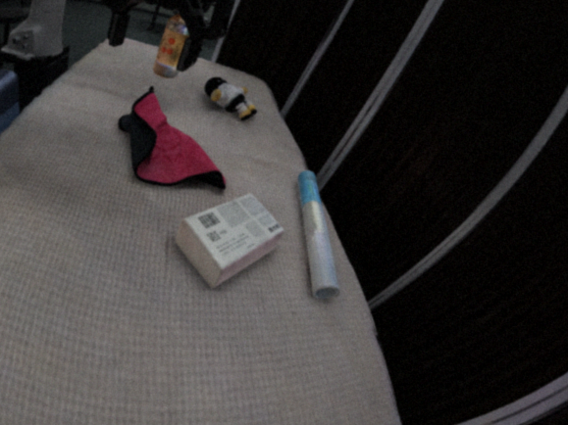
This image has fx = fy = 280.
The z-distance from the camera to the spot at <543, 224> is thirty-eight centimetres.
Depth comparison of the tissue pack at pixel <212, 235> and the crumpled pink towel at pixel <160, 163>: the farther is the crumpled pink towel.
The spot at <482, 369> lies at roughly thirty-four centimetres from the camera.
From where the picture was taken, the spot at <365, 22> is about eighty-eight centimetres away.
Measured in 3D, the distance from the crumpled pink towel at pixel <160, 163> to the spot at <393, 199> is sixty-eight centimetres.
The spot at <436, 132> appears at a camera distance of seventy centimetres.
